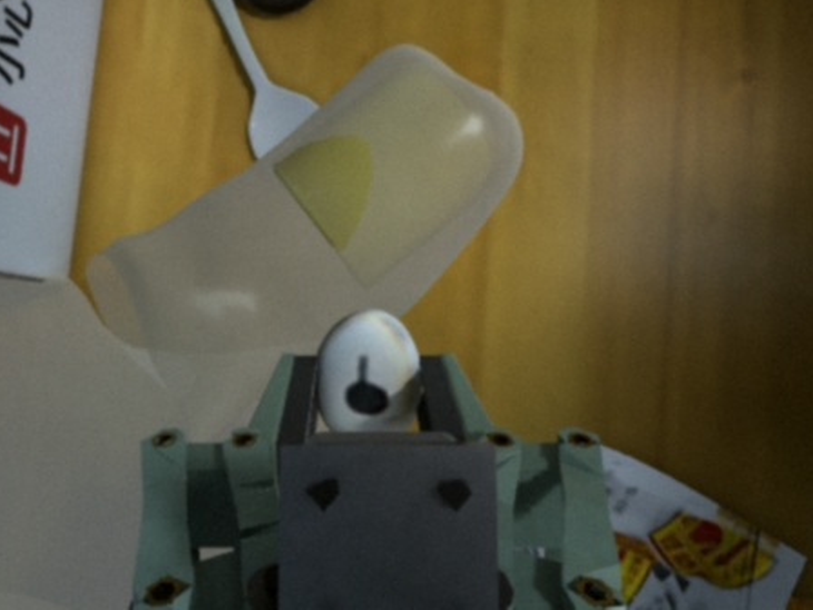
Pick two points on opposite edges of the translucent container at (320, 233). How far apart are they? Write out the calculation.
Actual size ~ 19.3 cm
Edge pixels: (149, 355), (505, 103)
Apparent size = sqrt((505 - 149)**2 + (355 - 103)**2) = 436 px
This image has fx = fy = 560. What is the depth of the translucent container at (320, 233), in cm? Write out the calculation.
Depth = focal length * actual size / apparent size = 560 * 19.3 / 436 = 24.8 cm
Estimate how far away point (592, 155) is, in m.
0.309
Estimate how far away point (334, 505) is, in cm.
7.0
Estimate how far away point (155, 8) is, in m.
0.329
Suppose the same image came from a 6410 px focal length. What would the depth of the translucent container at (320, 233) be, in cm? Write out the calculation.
Depth = focal length * actual size / apparent size = 6410 * 19.3 / 436 = 283.7 cm
